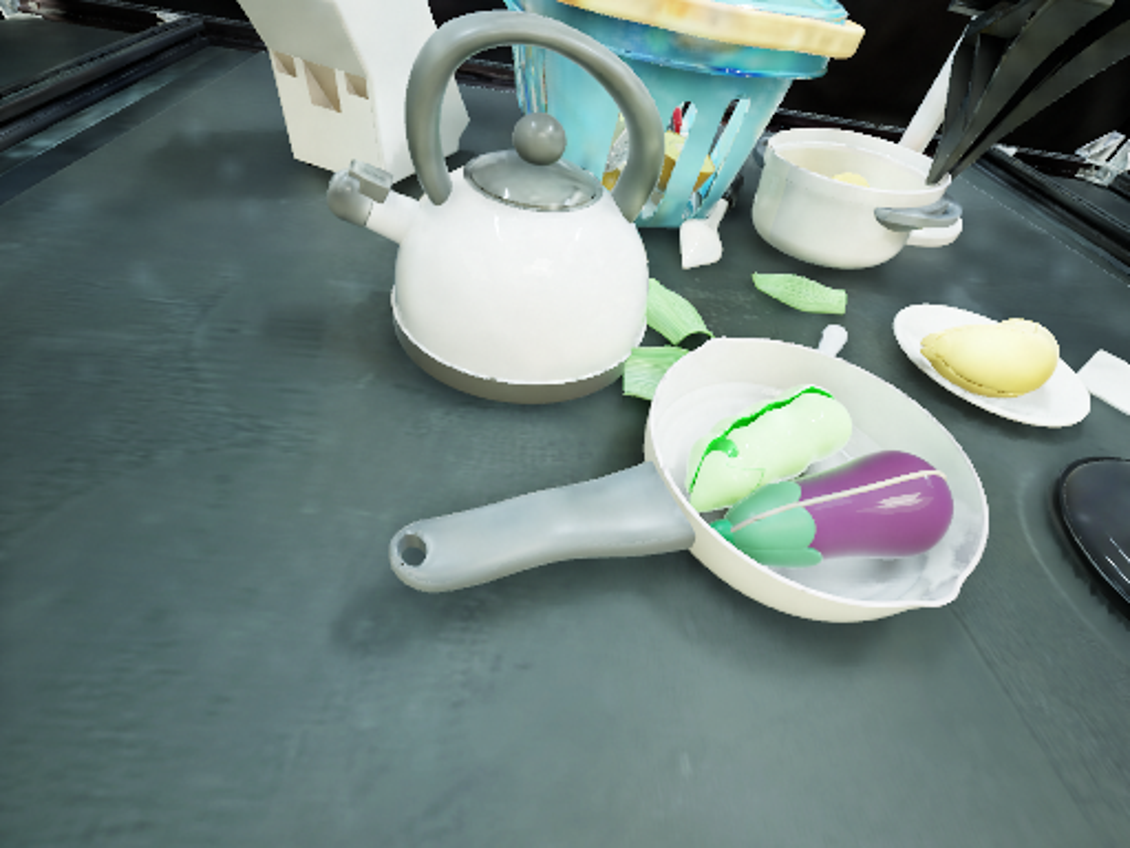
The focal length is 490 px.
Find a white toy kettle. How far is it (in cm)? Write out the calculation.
Pixel: (550, 303)
Edges: (329, 186), (633, 220)
Apparent size = sqrt((633 - 329)^2 + (220 - 186)^2) = 306 px
Real size: about 12.1 cm
Depth = focal length * real size / apparent size = 490 * 12.1 / 306 = 19.4 cm
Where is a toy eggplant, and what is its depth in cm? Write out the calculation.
Pixel: (826, 524)
Edges: (826, 470), (835, 560)
Apparent size = sqrt((835 - 826)^2 + (560 - 470)^2) = 90 px
Real size: about 2.9 cm
Depth = focal length * real size / apparent size = 490 * 2.9 / 90 = 15.8 cm
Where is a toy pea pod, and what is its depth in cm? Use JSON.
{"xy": [808, 416], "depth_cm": 18.8}
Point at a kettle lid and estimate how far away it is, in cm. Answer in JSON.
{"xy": [541, 186], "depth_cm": 18.8}
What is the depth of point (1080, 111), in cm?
57.5
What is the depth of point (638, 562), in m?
0.172
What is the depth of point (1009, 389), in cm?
23.8
